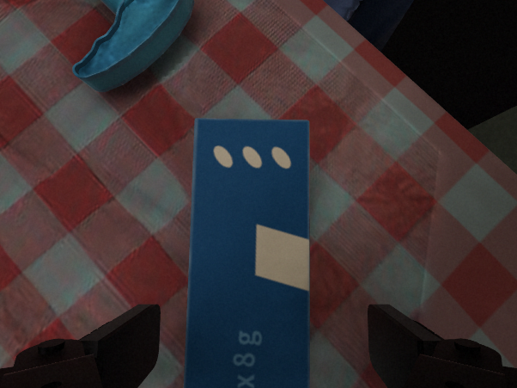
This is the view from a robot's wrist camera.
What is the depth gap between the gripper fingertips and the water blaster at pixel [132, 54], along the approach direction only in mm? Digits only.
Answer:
19
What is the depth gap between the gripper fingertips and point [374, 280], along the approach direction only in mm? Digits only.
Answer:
40
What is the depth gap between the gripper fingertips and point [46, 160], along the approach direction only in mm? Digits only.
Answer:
40
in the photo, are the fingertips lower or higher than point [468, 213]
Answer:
lower
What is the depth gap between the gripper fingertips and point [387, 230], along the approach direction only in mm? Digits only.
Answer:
41
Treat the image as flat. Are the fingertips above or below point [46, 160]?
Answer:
below
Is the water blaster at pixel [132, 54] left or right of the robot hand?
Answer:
left
